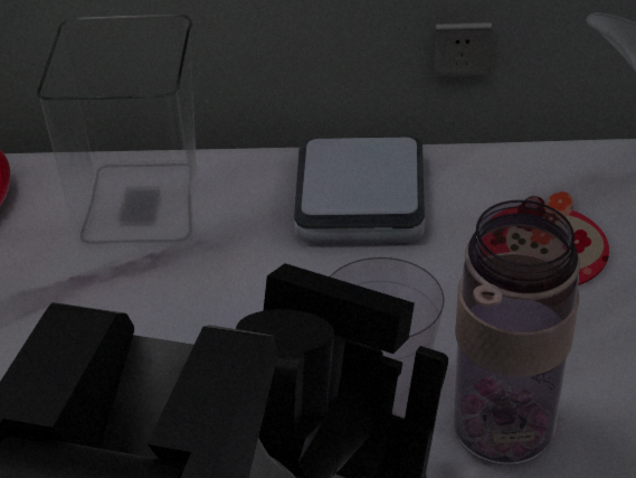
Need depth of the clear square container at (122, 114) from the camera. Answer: About 98.9 cm.
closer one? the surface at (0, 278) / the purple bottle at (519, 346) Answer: The purple bottle at (519, 346).
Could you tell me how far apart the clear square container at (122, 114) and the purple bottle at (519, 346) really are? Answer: About 40.0 cm.
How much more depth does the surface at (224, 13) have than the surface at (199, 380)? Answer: About 160.1 cm.
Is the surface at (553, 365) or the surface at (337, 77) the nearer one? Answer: The surface at (553, 365).
